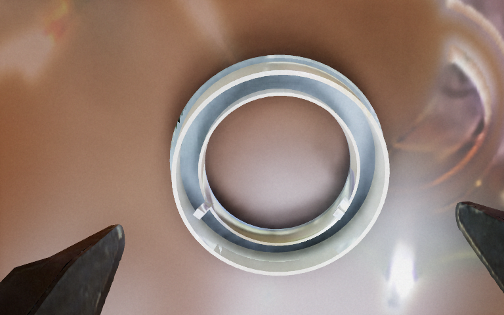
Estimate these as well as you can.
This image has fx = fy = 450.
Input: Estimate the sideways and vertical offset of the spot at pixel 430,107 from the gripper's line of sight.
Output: 57 mm right; 24 mm up
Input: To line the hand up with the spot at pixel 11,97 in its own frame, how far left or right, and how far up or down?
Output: 101 mm left; 28 mm up
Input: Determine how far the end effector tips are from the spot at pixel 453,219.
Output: 86 mm
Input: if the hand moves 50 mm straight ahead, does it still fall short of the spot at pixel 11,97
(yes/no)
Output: no
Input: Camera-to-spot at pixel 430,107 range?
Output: 171 mm
